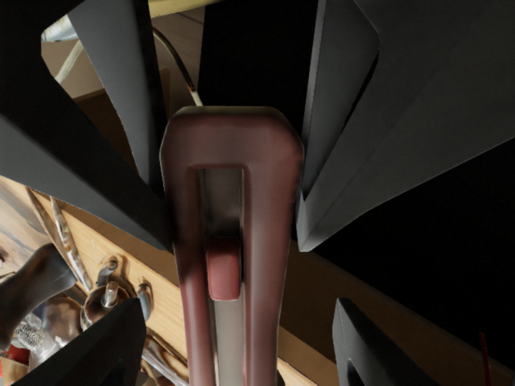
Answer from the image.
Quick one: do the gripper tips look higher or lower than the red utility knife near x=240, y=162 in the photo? lower
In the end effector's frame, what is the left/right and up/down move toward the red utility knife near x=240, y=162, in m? 0.001 meters to the right and 0.043 meters up
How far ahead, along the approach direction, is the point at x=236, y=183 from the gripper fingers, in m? ~0.013 meters
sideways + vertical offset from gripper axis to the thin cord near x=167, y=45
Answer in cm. 9.2 centimeters to the left and 5.6 centimeters up
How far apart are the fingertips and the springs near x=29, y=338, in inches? ~12.0 inches
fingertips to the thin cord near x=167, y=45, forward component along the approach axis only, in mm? ~317 millimeters
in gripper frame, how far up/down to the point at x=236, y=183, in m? 0.035 meters up
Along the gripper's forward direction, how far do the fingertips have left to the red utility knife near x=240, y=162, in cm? ~0.7 centimeters
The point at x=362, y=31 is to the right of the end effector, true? yes
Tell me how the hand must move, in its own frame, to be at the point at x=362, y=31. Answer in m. 0.028 meters to the right, 0.071 meters up and 0.012 meters forward
